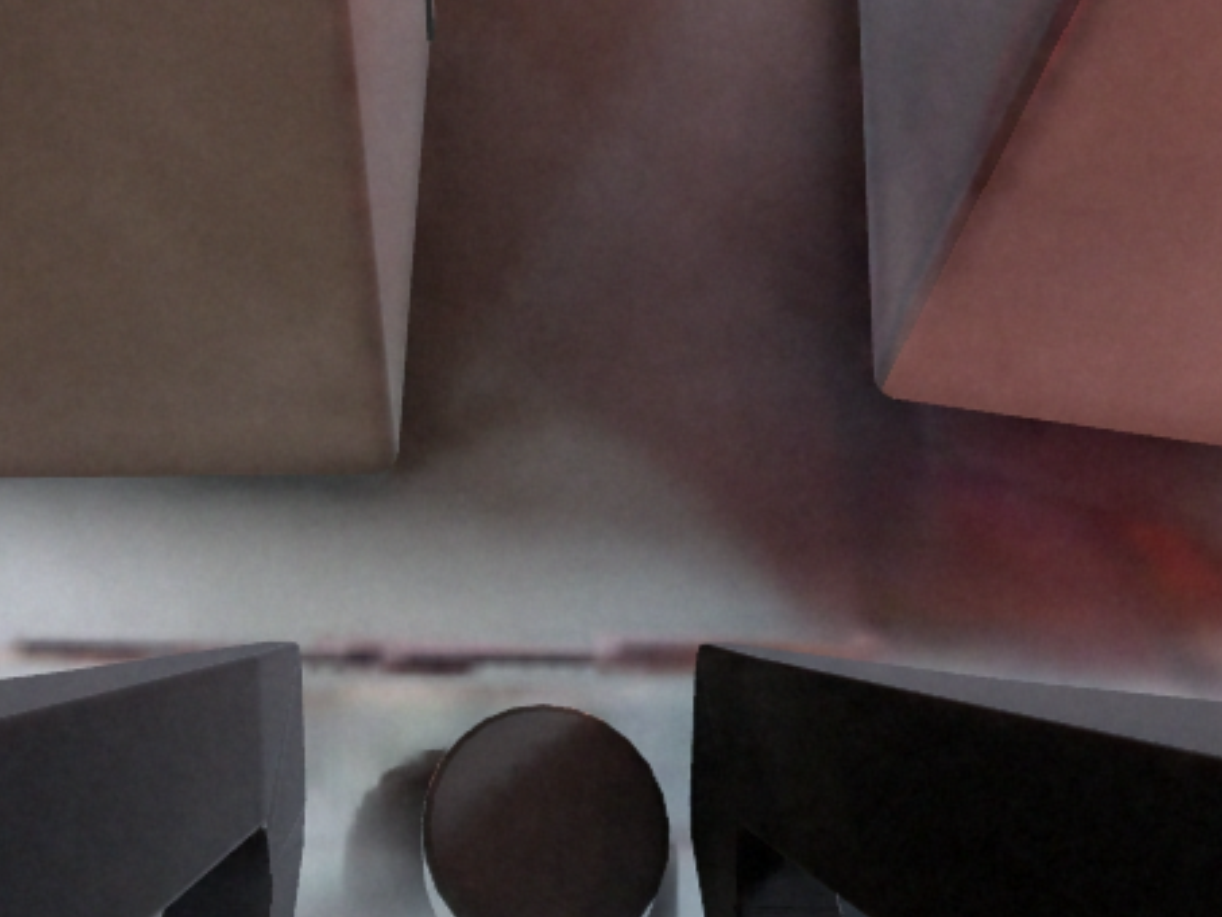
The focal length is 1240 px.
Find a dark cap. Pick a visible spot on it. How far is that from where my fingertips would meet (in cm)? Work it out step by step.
Where the fingertips would meet: pixel (498, 733), depth ≈ 8.7 cm
Dark cap: pixel (500, 867), depth ≈ 8.2 cm
Forward = object depth - fingertip depth = 8.2 - 8.7 = -0.5 cm
Right of the fingertips ≈ 0.0 cm
Down from the fingertips ≈ 0.7 cm
Total distance = sqrt(forward^2 + right^2 + down^2) = sqrt((-0.5)^2 + 0.0^2 + 0.7^2) = 0.9 cm
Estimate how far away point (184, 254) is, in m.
0.08
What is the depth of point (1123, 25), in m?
0.07
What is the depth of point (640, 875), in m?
0.08
